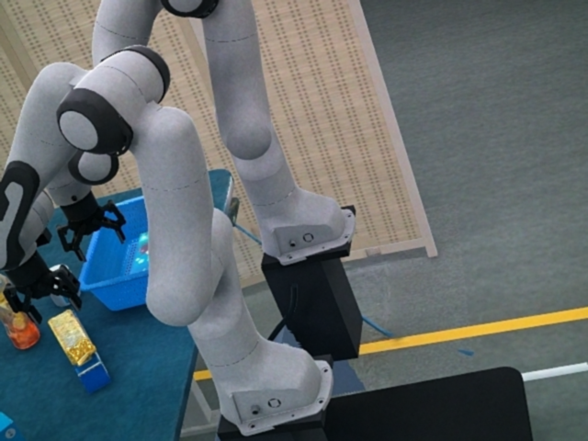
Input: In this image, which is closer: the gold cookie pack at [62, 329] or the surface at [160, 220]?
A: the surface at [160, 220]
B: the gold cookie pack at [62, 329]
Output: A: the surface at [160, 220]
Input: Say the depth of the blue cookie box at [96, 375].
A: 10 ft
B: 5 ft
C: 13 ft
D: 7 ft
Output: D: 7 ft
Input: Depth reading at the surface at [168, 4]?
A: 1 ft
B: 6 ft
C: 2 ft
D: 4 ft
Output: B: 6 ft
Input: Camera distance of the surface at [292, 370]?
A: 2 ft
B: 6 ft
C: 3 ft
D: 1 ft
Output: B: 6 ft
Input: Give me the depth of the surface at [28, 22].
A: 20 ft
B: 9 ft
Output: B: 9 ft
